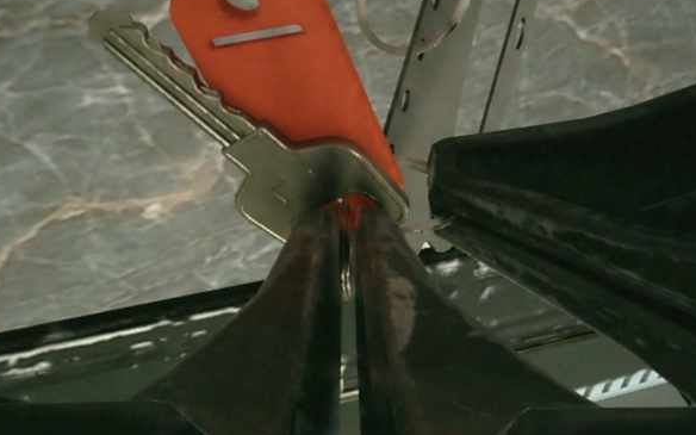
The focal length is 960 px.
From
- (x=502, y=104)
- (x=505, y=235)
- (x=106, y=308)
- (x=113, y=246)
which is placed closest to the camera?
(x=505, y=235)

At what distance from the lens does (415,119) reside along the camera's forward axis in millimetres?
180

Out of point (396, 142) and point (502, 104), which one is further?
point (502, 104)

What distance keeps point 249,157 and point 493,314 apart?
266mm

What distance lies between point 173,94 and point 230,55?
12mm

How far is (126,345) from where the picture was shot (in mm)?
324

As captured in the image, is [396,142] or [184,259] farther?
[184,259]

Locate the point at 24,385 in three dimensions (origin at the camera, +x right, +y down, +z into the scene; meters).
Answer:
(-0.108, 0.056, 0.319)

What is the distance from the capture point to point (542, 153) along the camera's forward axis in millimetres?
162

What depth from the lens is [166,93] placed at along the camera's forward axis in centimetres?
13.5

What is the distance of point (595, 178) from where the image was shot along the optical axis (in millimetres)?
155

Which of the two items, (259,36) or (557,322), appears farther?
(557,322)

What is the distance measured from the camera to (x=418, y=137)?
0.605ft

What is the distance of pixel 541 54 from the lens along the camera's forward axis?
11.97 inches

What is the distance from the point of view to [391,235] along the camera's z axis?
0.126 metres

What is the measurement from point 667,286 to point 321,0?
2.37 inches

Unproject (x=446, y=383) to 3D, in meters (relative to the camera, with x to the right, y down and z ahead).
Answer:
(0.008, 0.014, 0.080)

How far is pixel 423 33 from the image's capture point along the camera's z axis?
6.81 inches

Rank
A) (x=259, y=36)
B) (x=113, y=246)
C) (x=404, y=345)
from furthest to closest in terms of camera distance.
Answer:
(x=113, y=246) → (x=259, y=36) → (x=404, y=345)

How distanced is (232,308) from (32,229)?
79 millimetres

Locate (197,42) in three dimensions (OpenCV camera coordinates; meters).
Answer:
(-0.020, -0.024, 0.129)

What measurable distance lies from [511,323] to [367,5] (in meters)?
0.181

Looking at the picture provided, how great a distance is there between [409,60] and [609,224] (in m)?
0.050
